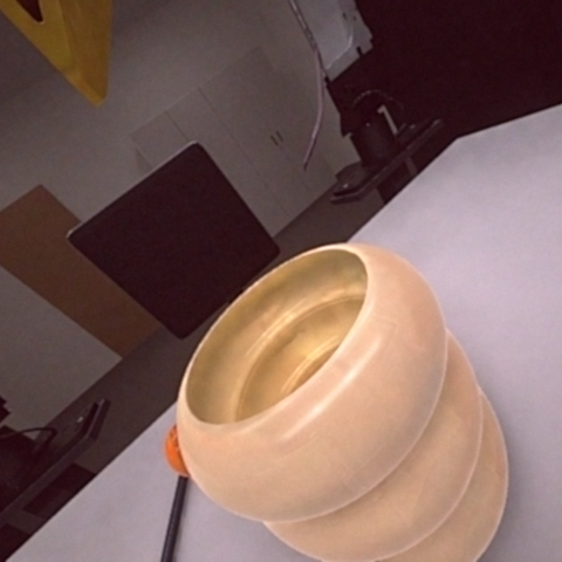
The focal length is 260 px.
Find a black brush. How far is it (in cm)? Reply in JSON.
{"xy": [169, 555], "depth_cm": 15.1}
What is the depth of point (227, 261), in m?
0.79
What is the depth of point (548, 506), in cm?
8.7
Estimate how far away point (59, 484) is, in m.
0.34
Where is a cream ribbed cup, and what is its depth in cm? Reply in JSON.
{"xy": [324, 343], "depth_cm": 16.0}
